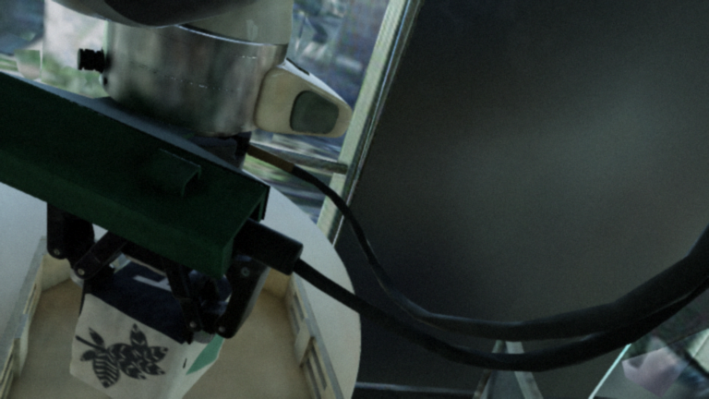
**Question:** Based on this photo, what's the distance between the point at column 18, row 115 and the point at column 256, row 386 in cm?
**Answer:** Roughly 40.5 cm in a straight line.

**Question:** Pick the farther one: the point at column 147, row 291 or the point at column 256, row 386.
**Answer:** That's the point at column 256, row 386.

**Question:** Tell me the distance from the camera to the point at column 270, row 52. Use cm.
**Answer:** About 22.6 cm.

